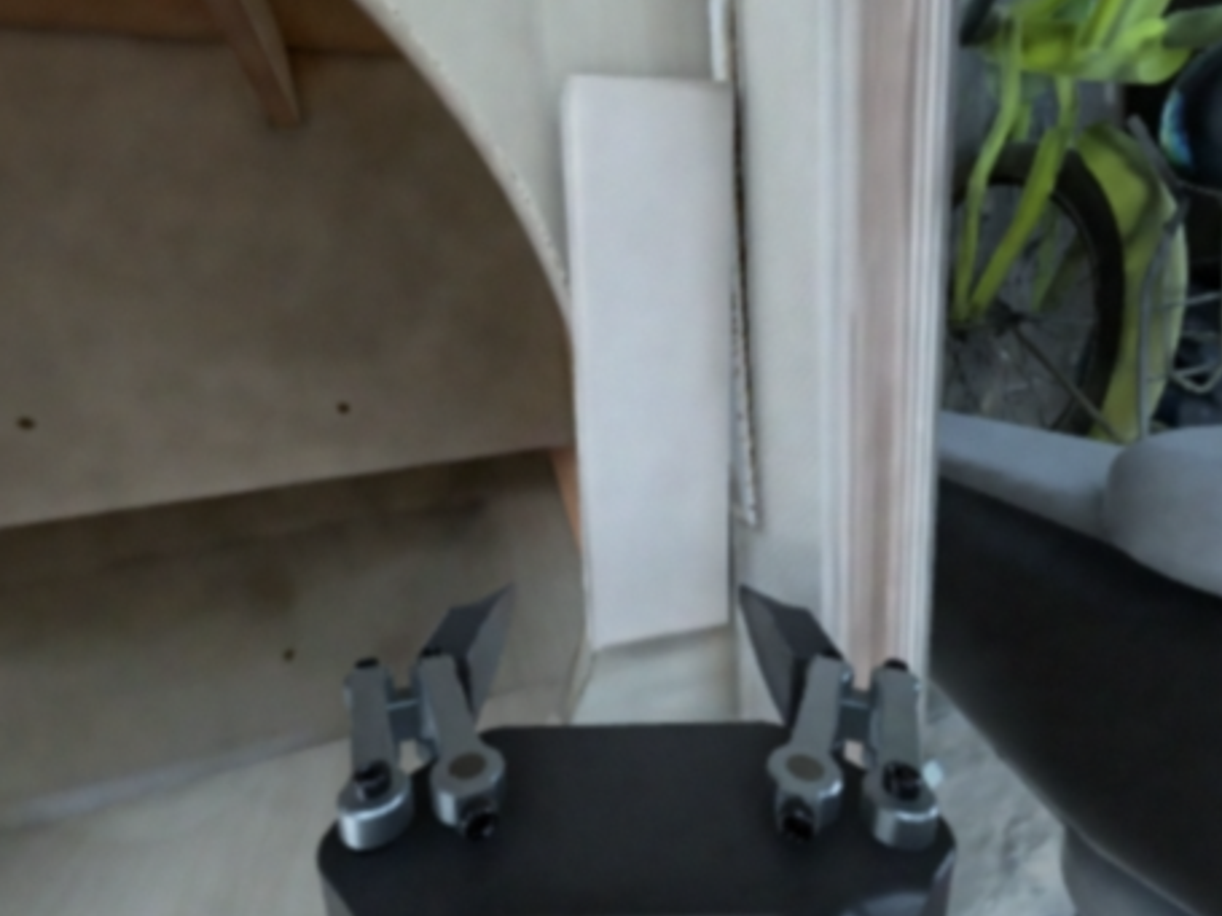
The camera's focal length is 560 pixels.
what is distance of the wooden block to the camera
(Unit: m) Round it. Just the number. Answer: 0.19
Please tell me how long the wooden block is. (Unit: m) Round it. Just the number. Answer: 0.18
